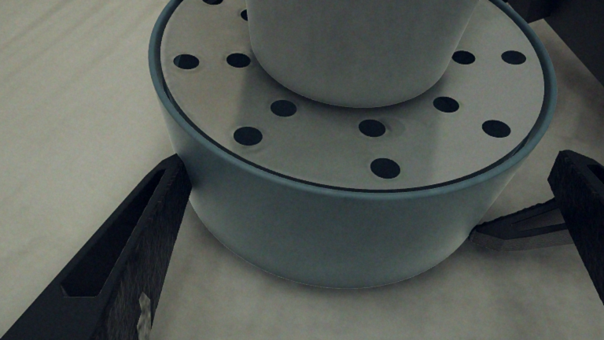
Query: Where along the depth axis is the blue grey round drip tray at column 313, row 245, counting from the camera?
Result: 11.1 centimetres
Query: Depth reading at the spot at column 596, row 5?
Result: 15.9 centimetres
Query: how far away is the spot at column 602, row 336 from the camera in this shot
Result: 12.7 centimetres
Query: quick q: the spot at column 54, row 288 farther from cam than the spot at column 268, row 238?
Result: no
Query: So how far away from us is the spot at column 291, row 129 in this picture?
Result: 10.7 centimetres
Query: What depth would a depth sensor at the camera report for the spot at column 269, row 189?
Result: 9.6 centimetres
Query: Check whether the distance from the camera to the spot at column 48, row 298 exceeds 3.3 centimetres.
Result: yes
Query: I'd like to know the distance between the blue grey round drip tray at column 313, row 245 and the spot at column 48, row 298.
Result: 5.9 centimetres
